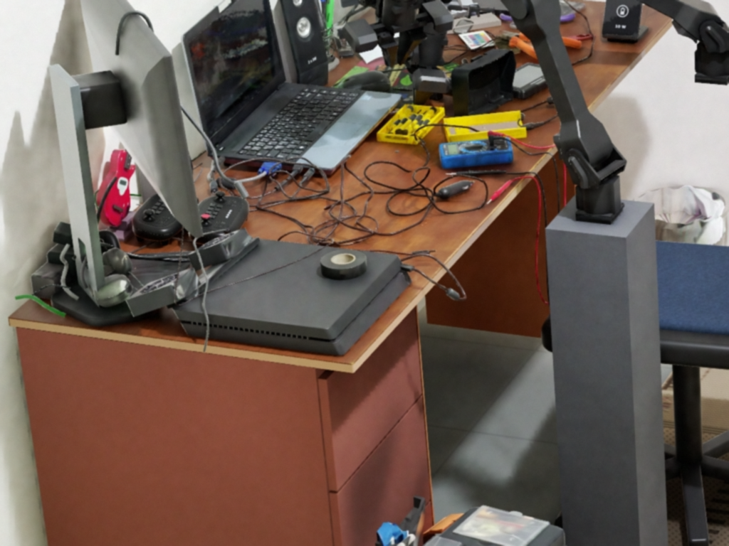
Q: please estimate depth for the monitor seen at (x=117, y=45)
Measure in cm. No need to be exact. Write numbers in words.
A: four hundred forty centimetres
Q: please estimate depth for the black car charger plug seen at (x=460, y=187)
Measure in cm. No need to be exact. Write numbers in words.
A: four hundred eighty-six centimetres
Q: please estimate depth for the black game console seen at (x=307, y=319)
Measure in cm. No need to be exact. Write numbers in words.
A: four hundred thirty-nine centimetres
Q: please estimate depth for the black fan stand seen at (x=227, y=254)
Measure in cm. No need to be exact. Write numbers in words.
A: four hundred fifty-eight centimetres
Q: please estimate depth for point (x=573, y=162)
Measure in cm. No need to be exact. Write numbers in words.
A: four hundred sixty-eight centimetres
